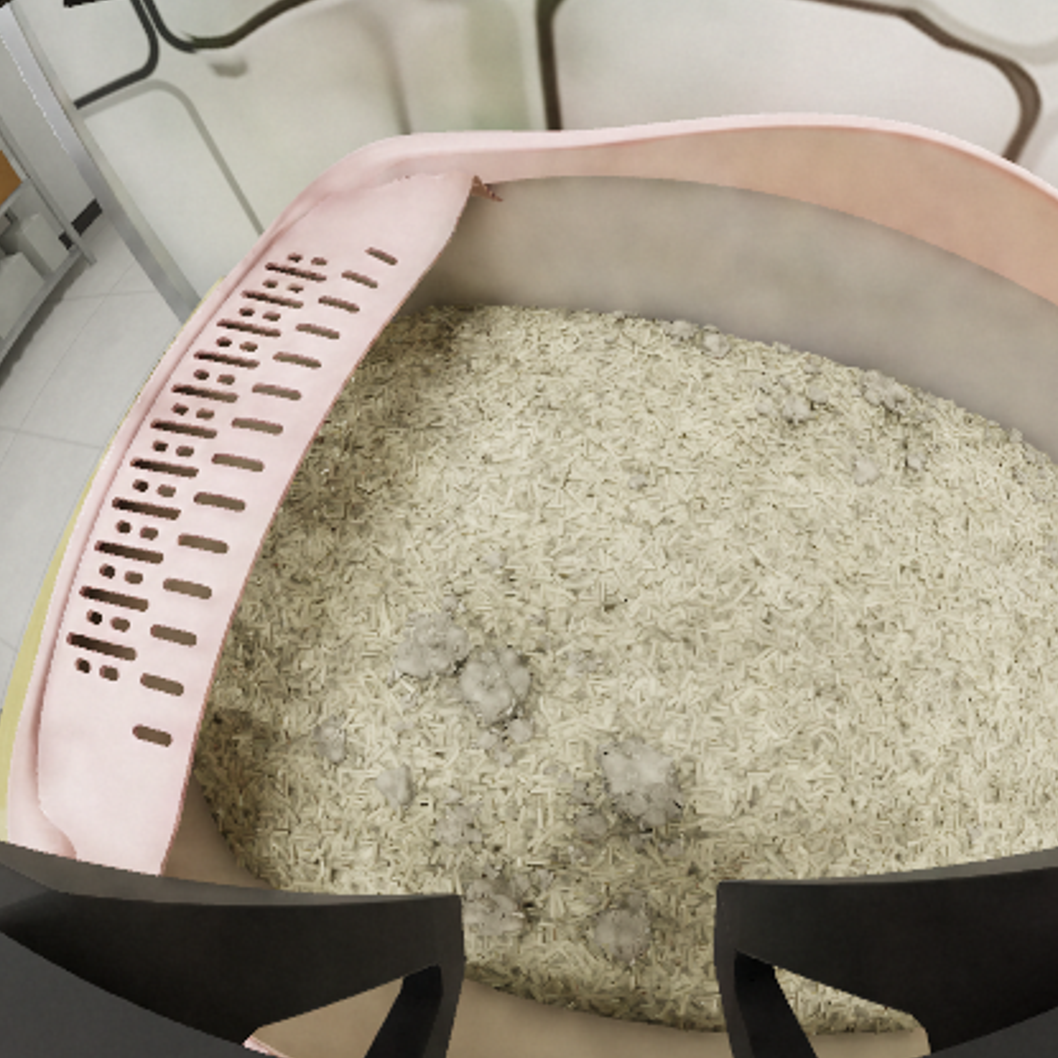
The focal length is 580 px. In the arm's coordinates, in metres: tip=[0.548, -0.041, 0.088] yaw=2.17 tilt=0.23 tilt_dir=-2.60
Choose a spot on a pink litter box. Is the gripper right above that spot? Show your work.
Pink litter box: pixel (791, 210)
Where the gripper would land: (589, 854)
Error right in the picture: about 0.075 m
Error up in the picture: about 0.223 m
Picture right, in the arm's axes = (cos(yaw), sin(yaw)) = (cos(2.17), sin(2.17)) = (-0.564, 0.826)
Picture up, in the arm's axes = (-sin(yaw), cos(yaw)) = (-0.826, -0.564)
Move = error right * picture right + error up * picture up = 0.075 * (-0.564, 0.826) + 0.223 * (-0.826, -0.564) = (-0.226, -0.064) m
Goal = tip + move = (0.548, -0.041) + (-0.226, -0.064) = (0.322, -0.105) m
Length of the move = sqrt((-0.226)^2 + (-0.064)^2) = 0.235 m
Lined up (within 0.02 m)? 0.235 >= 0.02, so no
